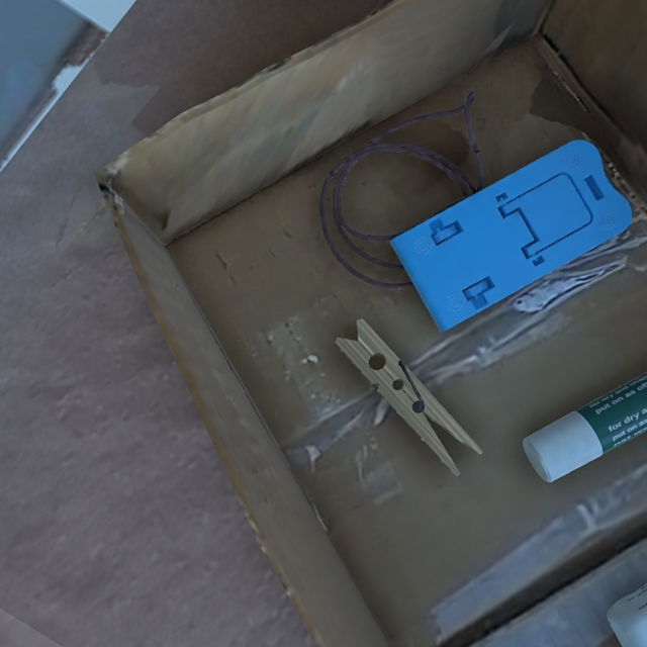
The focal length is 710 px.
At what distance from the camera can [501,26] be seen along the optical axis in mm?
244

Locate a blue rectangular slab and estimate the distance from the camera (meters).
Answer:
[490, 221], 0.242 meters

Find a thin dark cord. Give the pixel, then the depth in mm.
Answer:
[338, 214], 251 mm

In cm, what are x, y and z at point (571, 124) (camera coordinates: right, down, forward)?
(9.1, -7.3, 26.0)

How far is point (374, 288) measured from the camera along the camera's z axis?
253mm

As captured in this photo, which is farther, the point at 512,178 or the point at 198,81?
the point at 198,81

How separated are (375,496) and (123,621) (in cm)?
9.6

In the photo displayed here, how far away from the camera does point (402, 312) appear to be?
25.1cm

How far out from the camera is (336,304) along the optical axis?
253 millimetres

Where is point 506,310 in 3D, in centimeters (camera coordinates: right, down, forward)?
(6.5, -0.4, 25.0)

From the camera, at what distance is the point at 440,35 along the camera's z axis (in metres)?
0.23

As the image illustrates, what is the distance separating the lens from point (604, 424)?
224 millimetres

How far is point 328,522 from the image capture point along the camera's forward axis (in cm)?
24.2

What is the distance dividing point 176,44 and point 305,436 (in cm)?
15.7

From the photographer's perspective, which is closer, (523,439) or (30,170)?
(523,439)

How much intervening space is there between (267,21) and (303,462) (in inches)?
6.60

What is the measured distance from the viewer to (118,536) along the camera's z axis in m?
0.25

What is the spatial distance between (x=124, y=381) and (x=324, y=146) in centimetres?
11.1

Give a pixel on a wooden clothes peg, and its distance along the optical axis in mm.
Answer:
[413, 387], 233 mm

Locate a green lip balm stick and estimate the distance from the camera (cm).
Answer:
(629,402), 22.5 cm
